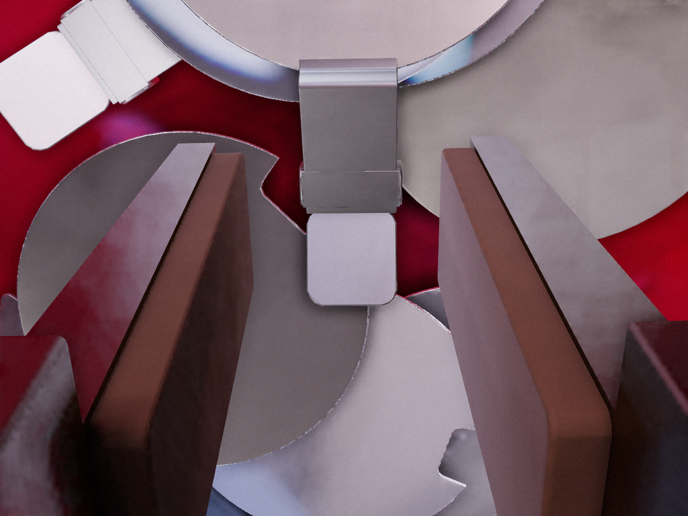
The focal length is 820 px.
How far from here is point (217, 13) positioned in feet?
0.354

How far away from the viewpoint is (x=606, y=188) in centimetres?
12.5

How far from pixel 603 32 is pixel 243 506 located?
105mm

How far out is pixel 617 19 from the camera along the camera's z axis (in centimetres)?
11.4

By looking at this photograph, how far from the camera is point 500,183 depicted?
0.070 m

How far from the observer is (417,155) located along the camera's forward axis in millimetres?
126

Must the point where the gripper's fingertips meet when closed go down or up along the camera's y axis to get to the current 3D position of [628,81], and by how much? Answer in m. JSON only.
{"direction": "up", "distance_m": 0.021}

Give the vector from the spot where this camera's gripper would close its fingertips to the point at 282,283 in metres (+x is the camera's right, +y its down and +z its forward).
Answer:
(-0.010, 0.008, 0.045)

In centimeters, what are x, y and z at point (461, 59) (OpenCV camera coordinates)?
(1.6, -2.8, 11.4)

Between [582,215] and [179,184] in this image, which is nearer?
[179,184]

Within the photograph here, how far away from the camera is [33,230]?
12.9 cm

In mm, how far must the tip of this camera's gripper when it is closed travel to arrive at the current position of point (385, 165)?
32

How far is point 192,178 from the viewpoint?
72 mm

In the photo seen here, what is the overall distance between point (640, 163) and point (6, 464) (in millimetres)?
110

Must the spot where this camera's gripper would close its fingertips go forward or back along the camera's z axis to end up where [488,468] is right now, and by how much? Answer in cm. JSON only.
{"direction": "back", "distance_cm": 2.7}

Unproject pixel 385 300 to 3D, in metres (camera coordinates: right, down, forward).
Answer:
(0.006, 0.006, 0.120)

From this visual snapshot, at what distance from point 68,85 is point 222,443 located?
2.46 inches

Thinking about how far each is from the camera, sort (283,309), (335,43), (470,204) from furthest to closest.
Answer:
1. (283,309)
2. (335,43)
3. (470,204)

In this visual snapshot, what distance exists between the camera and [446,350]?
5.33 inches

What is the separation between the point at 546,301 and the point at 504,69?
0.074m

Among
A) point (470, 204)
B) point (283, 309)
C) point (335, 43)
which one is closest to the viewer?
point (470, 204)

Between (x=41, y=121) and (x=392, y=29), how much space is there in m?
0.052

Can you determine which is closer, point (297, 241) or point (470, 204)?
point (470, 204)

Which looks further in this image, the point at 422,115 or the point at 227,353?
the point at 422,115

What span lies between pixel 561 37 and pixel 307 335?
0.194 feet

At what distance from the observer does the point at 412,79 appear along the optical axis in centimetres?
11.6

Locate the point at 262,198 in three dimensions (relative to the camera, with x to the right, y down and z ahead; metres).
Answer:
(-0.013, -0.009, 0.127)
